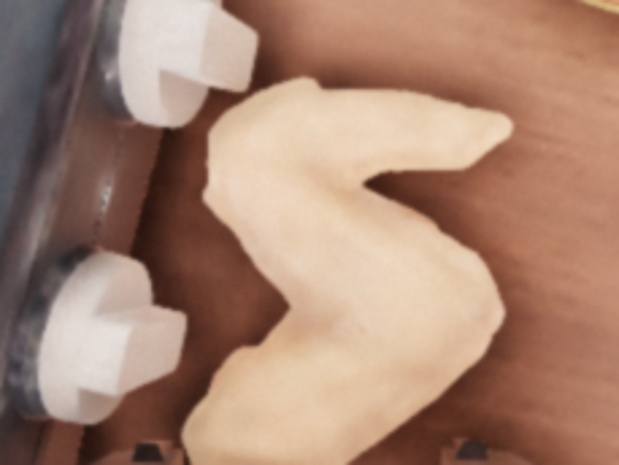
> How far does the chicken wing at x=323, y=374 lie from the point of view of this shot (inches)? A rough figure will do.
5 inches
> In three-dimensional space, how far apart are point x=371, y=277 and point x=77, y=385 (inches)? A rough figure will do.
2 inches
> Point x=77, y=385: less than 6 inches from camera? True or false?
True
> What's the length of the vector from point x=390, y=123 to point x=339, y=409 (inches)? A rough figure will do.
2 inches
> i need the depth for point x=339, y=409
Measure in inches. A rough figure will do.
5 inches
> What is the Euclidean distance between point x=66, y=104 and the chicken wing at x=323, y=374 (inches)? A rough figure will do.
2 inches
> Tell me the distance from the viewpoint to point x=66, y=104. Measure in inches. A rough figure will do.
4 inches
